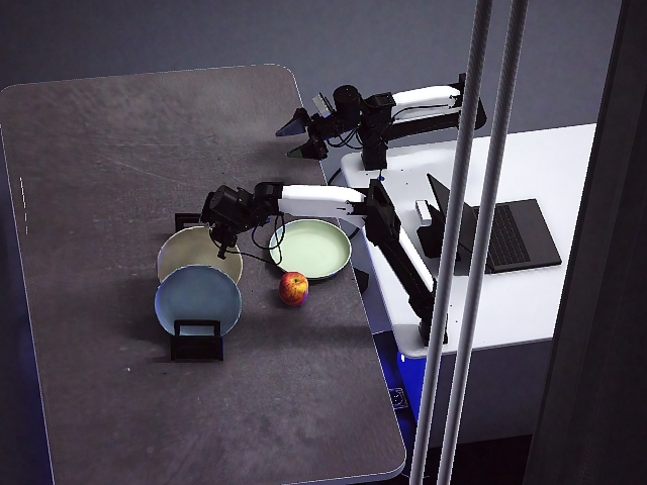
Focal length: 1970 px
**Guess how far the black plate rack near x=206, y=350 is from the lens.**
4.43m

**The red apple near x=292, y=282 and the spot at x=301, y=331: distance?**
0.12m

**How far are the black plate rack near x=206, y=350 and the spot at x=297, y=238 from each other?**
0.44m

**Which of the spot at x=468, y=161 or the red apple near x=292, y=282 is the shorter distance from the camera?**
the spot at x=468, y=161

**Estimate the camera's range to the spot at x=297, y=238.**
4.74m

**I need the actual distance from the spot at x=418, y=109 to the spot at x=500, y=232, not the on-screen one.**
0.37m

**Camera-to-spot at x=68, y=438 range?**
4.28m

